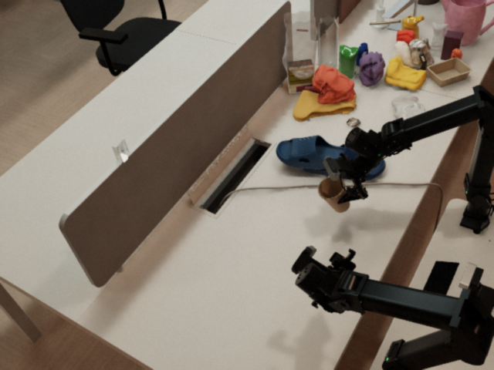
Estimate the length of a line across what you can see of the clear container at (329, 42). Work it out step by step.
Physical size ≈ 7.8 cm
Edges: (318, 42), (337, 42)
Size in pixels = 337 - 318 = 19 px
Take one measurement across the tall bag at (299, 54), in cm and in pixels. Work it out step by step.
Physical size ≈ 31.8 cm
Edges: (298, 92), (301, 10)
Size in pixels = √((301 - 298)² + (92 - 10)²) = 82 px
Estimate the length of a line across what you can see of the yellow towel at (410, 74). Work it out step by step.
Physical size ≈ 15.7 cm
Edges: (386, 68), (426, 79)
Size in pixels = √((426 - 386)² + (79 - 68)²) = 41 px
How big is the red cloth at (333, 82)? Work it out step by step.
Physical size ≈ 16.3 cm
Edges: (312, 84), (353, 81)
Size in pixels = √((353 - 312)² + (84 - 81)²) = 41 px
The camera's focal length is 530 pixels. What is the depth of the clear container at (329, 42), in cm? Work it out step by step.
Depth = focal length × physical size / size in pixels = 530 × 7.8 / 19 = 217.6 cm
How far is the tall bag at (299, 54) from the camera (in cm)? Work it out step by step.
Depth = focal length × physical size / size in pixels = 530 × 31.8 / 82 = 205.5 cm
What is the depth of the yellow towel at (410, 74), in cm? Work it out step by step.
Depth = focal length × physical size / size in pixels = 530 × 15.7 / 41 = 203.0 cm
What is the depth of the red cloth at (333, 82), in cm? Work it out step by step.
Depth = focal length × physical size / size in pixels = 530 × 16.3 / 41 = 210.7 cm
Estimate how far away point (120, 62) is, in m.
2.932
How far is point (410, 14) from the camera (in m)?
2.432
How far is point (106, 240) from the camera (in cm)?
150.9
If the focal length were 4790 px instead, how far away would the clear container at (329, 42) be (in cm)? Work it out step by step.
Depth = focal length × physical size / size in pixels = 4790 × 7.8 / 19 = 1966.4 cm
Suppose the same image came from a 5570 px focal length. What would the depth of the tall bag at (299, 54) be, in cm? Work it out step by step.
Depth = focal length × physical size / size in pixels = 5570 × 31.8 / 82 = 2160.1 cm
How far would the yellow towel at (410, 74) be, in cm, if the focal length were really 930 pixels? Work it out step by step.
Depth = focal length × physical size / size in pixels = 930 × 15.7 / 41 = 356.1 cm
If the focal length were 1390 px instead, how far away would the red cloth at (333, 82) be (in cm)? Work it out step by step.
Depth = focal length × physical size / size in pixels = 1390 × 16.3 / 41 = 552.6 cm
